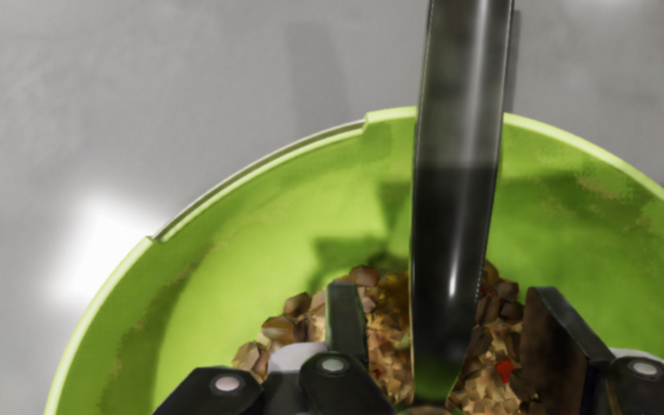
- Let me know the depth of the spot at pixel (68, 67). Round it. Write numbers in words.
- ten inches
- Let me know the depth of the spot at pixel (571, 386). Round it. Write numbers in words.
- five inches
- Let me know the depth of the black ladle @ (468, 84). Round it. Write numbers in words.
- seven inches
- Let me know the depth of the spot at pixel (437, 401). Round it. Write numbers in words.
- eight inches
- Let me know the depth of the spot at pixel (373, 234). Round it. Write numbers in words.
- nine inches
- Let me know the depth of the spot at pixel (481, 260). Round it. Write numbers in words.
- seven inches
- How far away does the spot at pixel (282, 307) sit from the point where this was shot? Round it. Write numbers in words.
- nine inches
